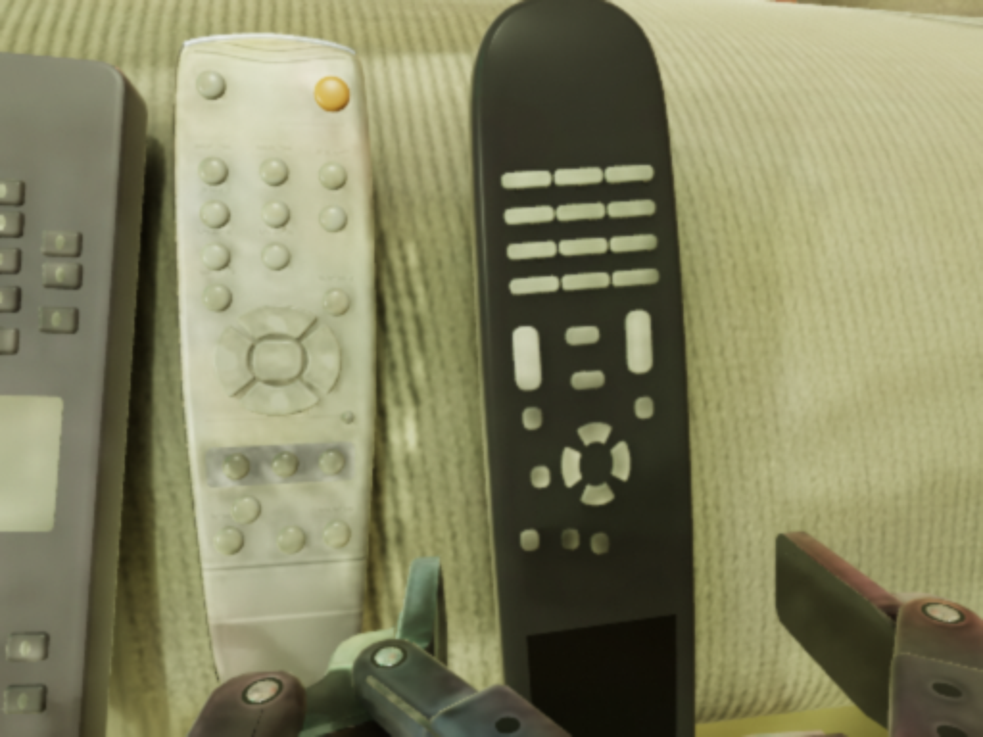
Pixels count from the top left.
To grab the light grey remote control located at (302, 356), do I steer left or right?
left
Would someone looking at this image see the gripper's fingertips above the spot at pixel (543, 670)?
yes
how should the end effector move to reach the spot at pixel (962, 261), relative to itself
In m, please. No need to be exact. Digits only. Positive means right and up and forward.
+0.13, +0.07, +0.07
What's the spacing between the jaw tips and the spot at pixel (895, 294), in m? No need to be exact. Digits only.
0.14
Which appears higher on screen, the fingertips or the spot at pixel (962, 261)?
the spot at pixel (962, 261)
